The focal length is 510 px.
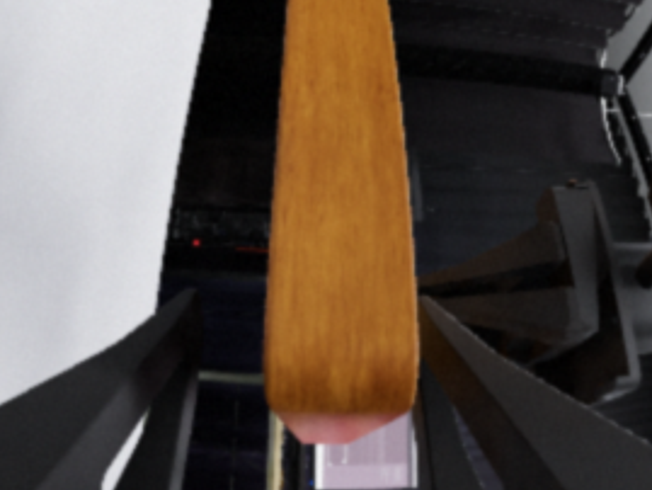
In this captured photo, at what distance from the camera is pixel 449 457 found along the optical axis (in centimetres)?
9.6

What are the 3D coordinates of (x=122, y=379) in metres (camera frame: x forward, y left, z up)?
(0.068, 0.029, -0.020)

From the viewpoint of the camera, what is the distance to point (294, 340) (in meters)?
0.065

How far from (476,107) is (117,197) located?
1.730 m

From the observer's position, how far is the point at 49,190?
0.839ft

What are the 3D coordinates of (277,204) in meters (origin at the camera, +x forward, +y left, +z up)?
(0.073, 0.007, 0.006)

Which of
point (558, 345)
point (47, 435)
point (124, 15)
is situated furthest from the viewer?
point (124, 15)

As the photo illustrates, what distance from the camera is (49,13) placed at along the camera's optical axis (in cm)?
22.7

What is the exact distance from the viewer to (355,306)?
0.067 m

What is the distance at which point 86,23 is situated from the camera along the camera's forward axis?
0.904 feet

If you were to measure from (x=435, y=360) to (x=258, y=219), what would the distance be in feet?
6.019

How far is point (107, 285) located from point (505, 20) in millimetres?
1866

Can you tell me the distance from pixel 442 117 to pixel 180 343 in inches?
74.40

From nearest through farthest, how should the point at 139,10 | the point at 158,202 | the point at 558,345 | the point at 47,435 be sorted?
the point at 47,435
the point at 558,345
the point at 139,10
the point at 158,202

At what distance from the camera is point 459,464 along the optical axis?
3.76 inches

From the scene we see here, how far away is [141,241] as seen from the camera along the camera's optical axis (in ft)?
1.441

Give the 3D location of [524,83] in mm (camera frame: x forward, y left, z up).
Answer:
(1623, -703, 550)

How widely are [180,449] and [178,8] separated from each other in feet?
1.678

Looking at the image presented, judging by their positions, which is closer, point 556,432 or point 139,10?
point 556,432

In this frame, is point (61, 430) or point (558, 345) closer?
point (61, 430)

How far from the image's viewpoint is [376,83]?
8.3cm

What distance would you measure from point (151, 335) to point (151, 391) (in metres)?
0.010

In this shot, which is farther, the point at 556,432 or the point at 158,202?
the point at 158,202
